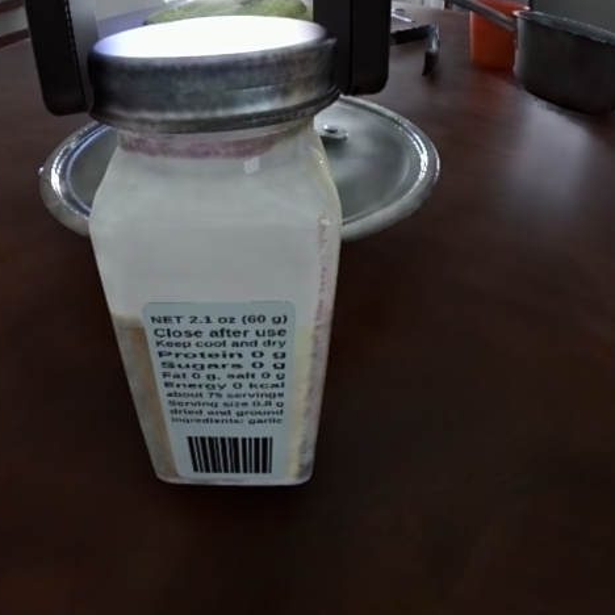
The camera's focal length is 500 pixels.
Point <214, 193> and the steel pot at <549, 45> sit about 48 centimetres from each other.
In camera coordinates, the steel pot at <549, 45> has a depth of 40 centimetres.
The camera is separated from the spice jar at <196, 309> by 8 centimetres.
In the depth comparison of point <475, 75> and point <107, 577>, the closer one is point <107, 577>.
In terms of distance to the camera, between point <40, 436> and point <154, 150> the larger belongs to point <40, 436>.
